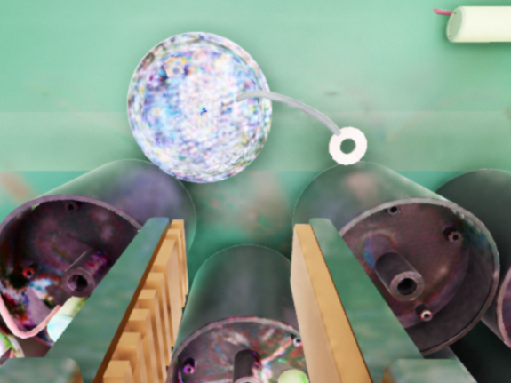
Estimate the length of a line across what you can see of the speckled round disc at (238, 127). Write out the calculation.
True span ≈ 6.0 cm
Edge pixels: (200, 182), (268, 85)
Apparent span = √((268 - 200)² + (182 - 85)²) = 118 px
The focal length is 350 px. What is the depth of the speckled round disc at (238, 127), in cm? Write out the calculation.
Distance from the camera = focal length · true span / apparent span = 350 · 6.0 / 118 = 17.8 cm
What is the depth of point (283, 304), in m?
0.17
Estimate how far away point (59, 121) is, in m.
0.20
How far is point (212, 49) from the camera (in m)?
0.17
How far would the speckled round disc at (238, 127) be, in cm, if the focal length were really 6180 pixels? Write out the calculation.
Distance from the camera = focal length · true span / apparent span = 6180 · 6.0 / 118 = 314.2 cm
